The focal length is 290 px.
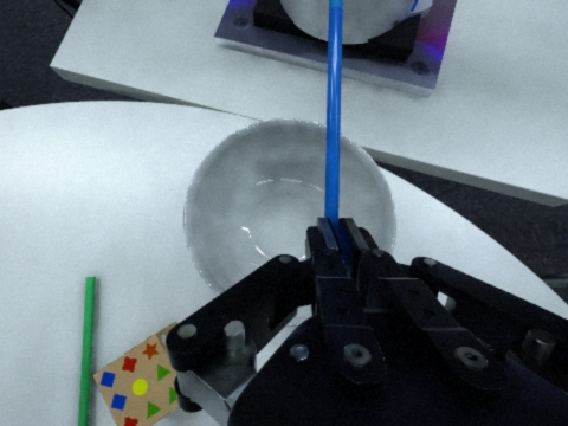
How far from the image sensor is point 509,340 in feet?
0.318

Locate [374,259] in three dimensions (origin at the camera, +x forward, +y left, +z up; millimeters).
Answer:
(122, -37, -19)

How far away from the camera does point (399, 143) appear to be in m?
0.319

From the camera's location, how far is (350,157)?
235mm

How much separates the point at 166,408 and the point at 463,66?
1.448ft

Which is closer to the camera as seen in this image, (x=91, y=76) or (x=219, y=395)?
(x=219, y=395)

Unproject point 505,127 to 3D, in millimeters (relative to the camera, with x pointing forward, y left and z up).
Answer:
(329, -239, 93)

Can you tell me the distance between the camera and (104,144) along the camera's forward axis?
0.988ft

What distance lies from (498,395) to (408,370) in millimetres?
18

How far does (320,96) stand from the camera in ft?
1.073

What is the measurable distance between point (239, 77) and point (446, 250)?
0.284 meters

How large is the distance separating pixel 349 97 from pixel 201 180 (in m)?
0.202

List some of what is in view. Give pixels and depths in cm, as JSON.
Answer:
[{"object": "blue straw", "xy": [336, 124], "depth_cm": 17.0}]

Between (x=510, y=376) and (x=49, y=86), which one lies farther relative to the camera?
(x=49, y=86)

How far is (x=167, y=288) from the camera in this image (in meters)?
0.275

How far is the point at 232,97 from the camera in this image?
0.322 metres

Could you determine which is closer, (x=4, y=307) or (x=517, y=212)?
(x=4, y=307)

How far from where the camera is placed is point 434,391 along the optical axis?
7.2 cm
